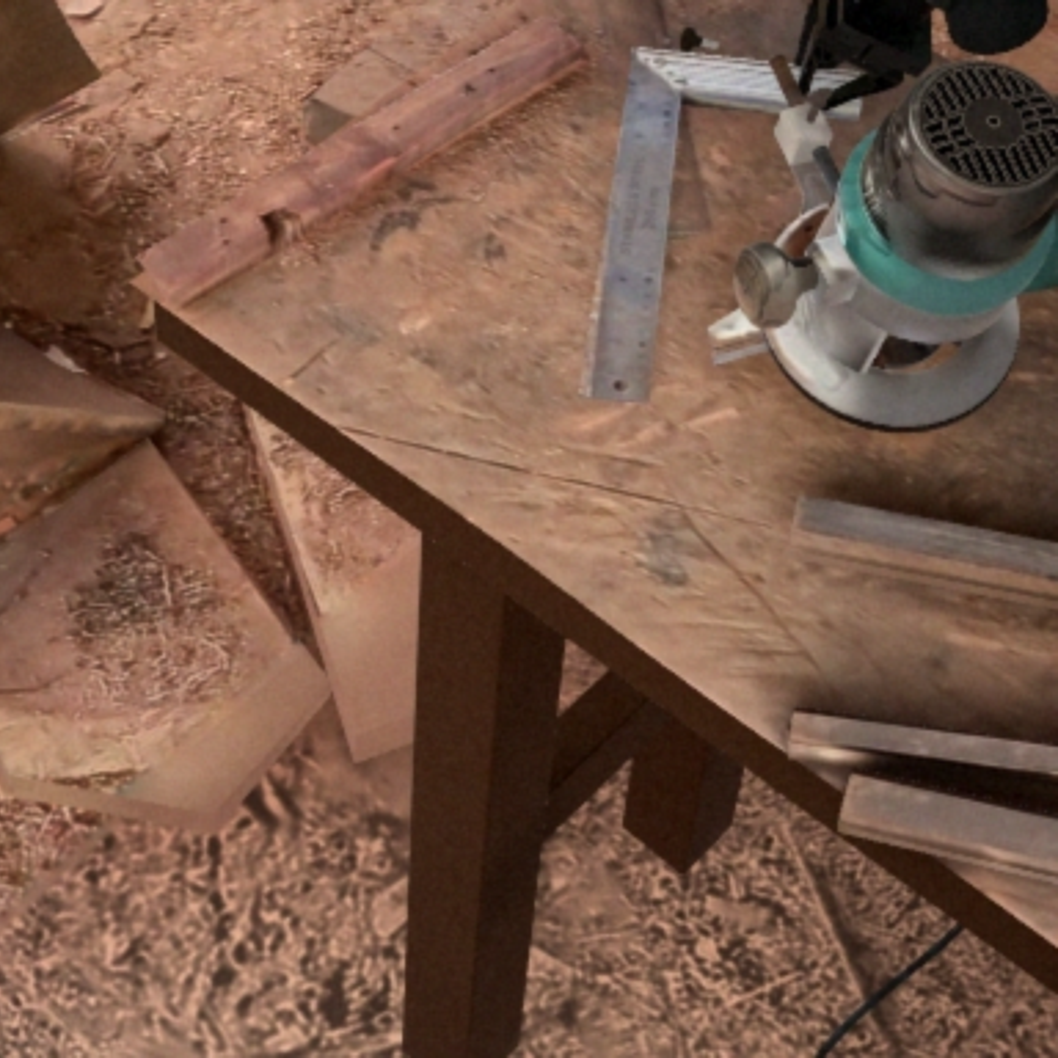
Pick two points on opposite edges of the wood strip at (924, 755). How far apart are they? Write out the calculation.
Real size ≈ 2.8 cm
Endpoints: (921, 779), (929, 724)
Size in the image = sqrt((929 - 921)^2 + (779 - 724)^2) = 56 px
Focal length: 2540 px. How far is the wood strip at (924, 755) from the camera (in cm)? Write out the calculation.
Depth = focal length * real size / size in the image = 2540 * 2.8 / 56 = 127.0 cm
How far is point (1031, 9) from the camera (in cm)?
143.5
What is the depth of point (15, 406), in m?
2.191
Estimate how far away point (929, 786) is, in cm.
129.0
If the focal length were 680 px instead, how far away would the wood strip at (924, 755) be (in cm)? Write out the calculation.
Depth = focal length * real size / size in the image = 680 * 2.8 / 56 = 34.0 cm
